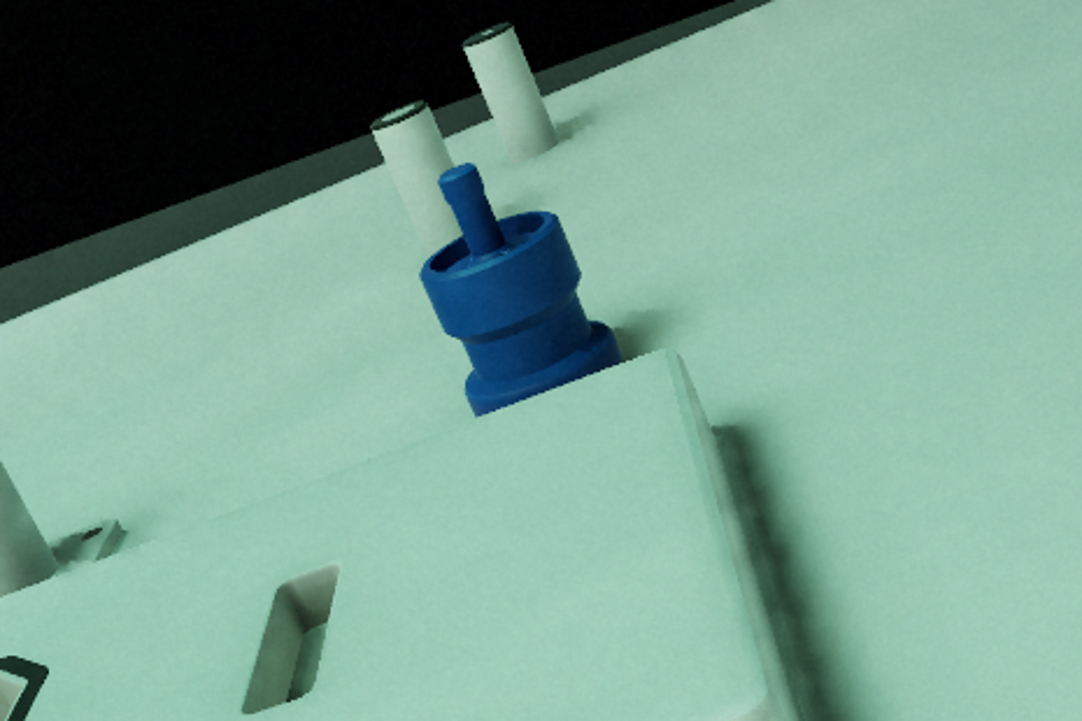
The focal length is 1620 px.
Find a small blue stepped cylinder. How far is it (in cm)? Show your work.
Pixel: (508, 343)
Opposite edges: (433, 306), (572, 251)
Apparent size = sqrt((572 - 433)^2 + (306 - 251)^2) = 149 px
Physical size: about 1.3 cm
Distance = focal length * physical size / apparent size = 1620 * 1.3 / 149 = 14.1 cm
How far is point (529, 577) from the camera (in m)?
0.09
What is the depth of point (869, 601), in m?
0.09
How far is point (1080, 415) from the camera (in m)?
0.10
